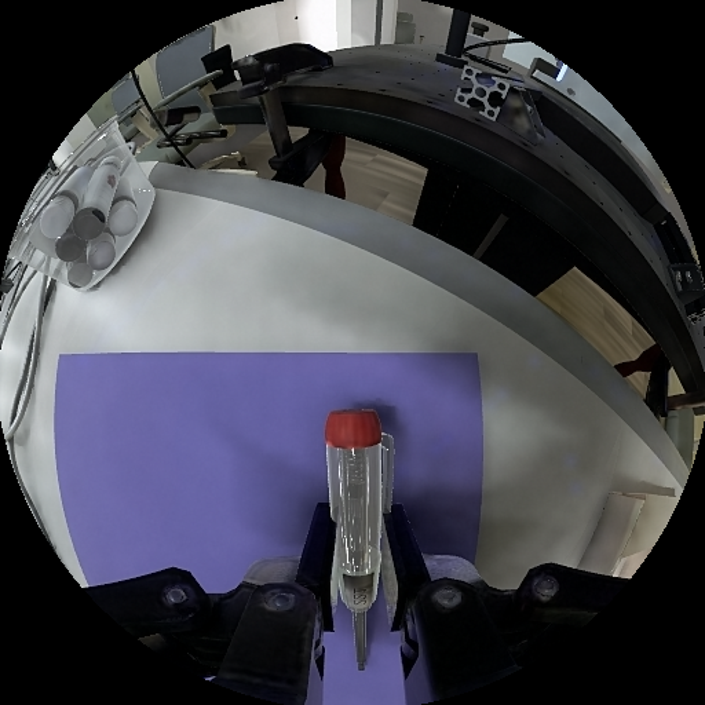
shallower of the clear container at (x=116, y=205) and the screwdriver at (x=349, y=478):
The screwdriver
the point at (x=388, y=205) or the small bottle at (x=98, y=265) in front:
The small bottle at (x=98, y=265)
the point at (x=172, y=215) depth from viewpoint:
11.0 centimetres
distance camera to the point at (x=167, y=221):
10.9 centimetres
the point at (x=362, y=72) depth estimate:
10.2 centimetres
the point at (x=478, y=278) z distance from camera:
10.0 centimetres
